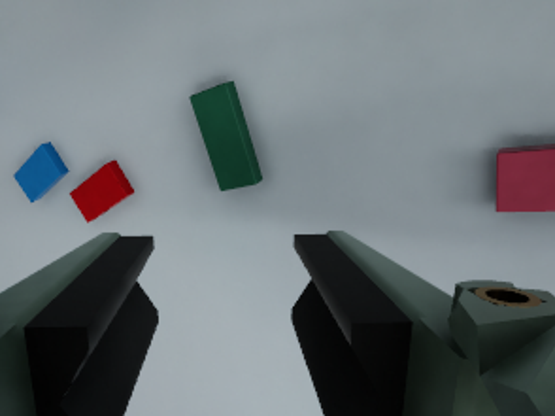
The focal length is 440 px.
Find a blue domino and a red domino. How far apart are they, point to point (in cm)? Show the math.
Blue domino: at (50, 173), depth ≈ 26.6 cm
Red domino: at (112, 186), depth ≈ 24.3 cm
Difference in the image plane ≈ 4.6 cm
Depth difference = 26.6 - 24.3 = 2.3 cm
Total distance = √(difference in the image plane² + depth difference²) = √(4.6² + 2.3²) = 5.1 cm
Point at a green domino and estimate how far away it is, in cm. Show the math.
Location: (227, 159)
Opposite edges: (211, 89), (244, 186)
Size in pixels = √((244 - 211)² + (186 - 89)²) = 102 px
True size ≈ 4.3 cm
Depth = focal length · true size / size in pixels = 440 · 4.3 / 102 = 18.5 cm
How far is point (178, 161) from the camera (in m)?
0.221
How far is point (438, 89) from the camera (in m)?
0.150
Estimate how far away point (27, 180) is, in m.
0.281
